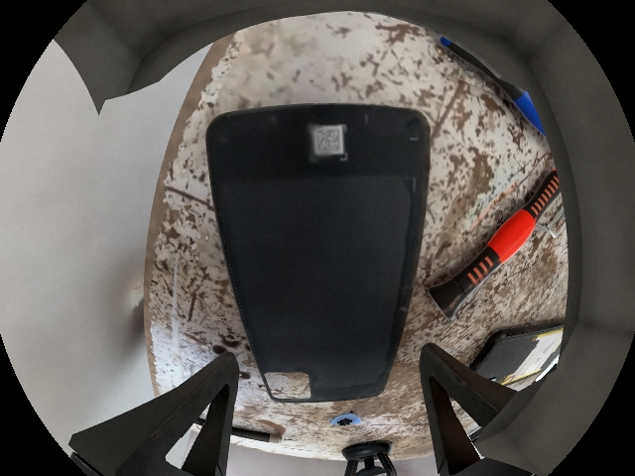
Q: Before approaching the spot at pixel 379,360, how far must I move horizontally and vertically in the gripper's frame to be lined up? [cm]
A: right: 2.7cm, then down: 1.1cm
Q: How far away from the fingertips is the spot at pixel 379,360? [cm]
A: 3.0cm
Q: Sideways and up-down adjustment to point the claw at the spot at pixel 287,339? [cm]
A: left: 1.9cm, then up: 0.9cm
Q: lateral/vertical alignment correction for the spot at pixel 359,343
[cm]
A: right: 1.4cm, then up: 0.4cm
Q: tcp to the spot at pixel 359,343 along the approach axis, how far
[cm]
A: 0.7cm
